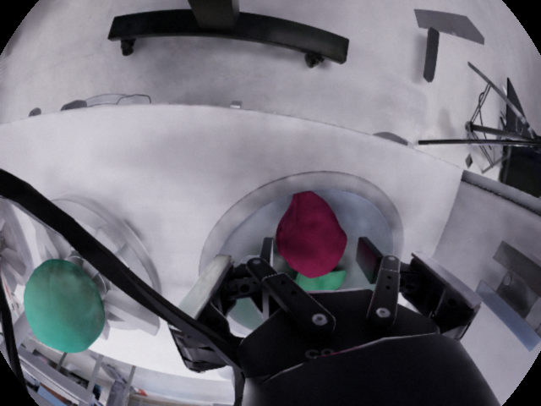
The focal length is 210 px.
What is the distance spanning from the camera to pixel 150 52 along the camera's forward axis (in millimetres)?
403

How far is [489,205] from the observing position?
10.4cm

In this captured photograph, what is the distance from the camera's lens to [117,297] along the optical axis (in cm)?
11.9

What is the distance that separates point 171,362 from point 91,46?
0.806 m

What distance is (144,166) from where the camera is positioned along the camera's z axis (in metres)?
0.107

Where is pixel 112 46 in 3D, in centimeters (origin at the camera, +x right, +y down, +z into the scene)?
(-45.4, -45.2, 37.0)

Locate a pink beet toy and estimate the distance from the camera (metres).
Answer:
(318, 230), 0.149 metres

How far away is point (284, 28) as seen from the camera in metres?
0.361

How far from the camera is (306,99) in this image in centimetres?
49.9

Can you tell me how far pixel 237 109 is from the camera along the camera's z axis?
4.07 inches

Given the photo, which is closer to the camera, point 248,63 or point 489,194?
point 489,194

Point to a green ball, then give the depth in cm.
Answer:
[52, 285], 6.8 cm

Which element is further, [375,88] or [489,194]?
[375,88]

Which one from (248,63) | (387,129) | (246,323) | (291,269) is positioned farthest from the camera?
(387,129)

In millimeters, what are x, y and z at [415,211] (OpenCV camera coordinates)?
(114, 7, 140)

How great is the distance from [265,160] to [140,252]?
0.326 feet

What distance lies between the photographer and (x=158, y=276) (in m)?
0.133

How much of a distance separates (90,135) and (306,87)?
1.679ft

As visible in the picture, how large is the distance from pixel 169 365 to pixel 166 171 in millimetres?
235
